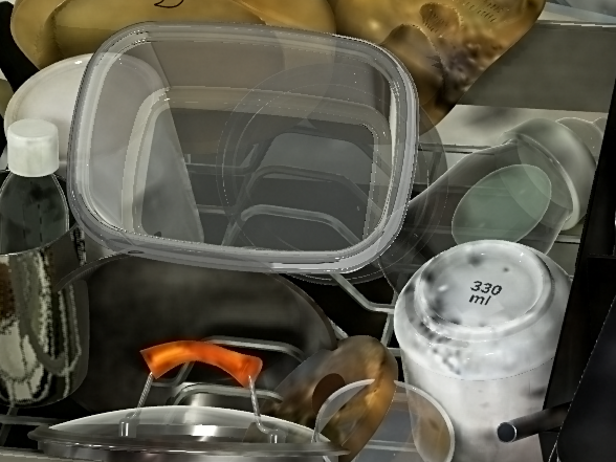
Quick one: is the clear container at (317, 180) under 0.07 meters wide?
A. No
B. Yes
Answer: A
